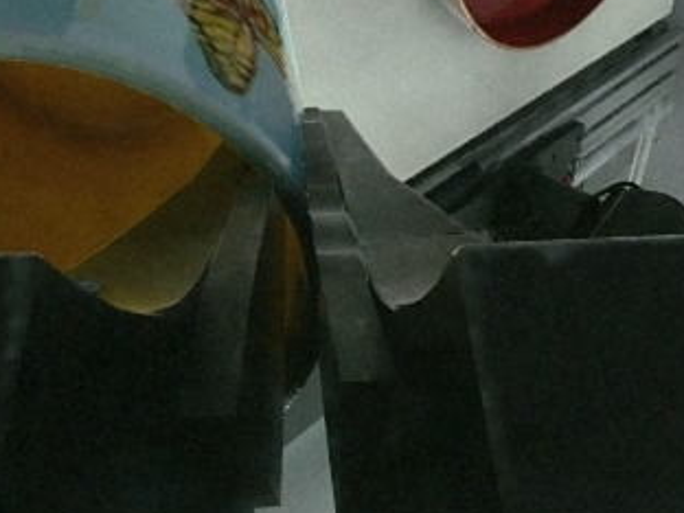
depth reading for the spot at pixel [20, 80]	208 millimetres.
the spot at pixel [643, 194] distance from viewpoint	600 millimetres.
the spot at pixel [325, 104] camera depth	450 millimetres.
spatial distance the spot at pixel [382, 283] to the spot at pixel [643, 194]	567 millimetres.
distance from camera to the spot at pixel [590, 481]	33 millimetres.
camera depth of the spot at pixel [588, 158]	796 millimetres.
